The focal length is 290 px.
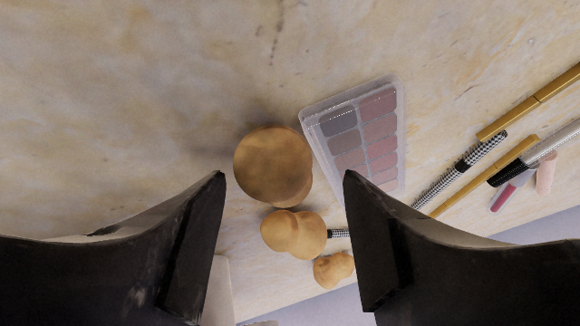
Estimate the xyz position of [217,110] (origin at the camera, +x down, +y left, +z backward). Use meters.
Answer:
(-0.025, 0.034, -0.135)

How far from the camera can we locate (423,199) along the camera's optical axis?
0.282 metres

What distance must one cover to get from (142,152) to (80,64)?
0.053 m

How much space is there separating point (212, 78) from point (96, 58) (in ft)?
0.132

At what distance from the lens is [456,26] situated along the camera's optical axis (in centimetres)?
12.9

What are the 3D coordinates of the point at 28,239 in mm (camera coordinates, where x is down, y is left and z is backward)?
(11, 38, -42)

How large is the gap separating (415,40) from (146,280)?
137mm

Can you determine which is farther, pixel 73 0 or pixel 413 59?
pixel 413 59

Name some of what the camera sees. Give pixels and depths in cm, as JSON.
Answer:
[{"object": "gold pencil", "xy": [562, 81], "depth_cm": 17.5}]

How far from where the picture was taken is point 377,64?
0.136 metres

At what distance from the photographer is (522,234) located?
0.539 m

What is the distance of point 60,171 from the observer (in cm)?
14.3

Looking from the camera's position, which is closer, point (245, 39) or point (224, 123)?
point (245, 39)

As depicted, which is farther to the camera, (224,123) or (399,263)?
(224,123)

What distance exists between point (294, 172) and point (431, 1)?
3.50 inches

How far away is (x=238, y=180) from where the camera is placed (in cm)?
13.9

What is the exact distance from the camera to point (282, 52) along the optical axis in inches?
4.66

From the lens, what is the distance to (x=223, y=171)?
176 mm
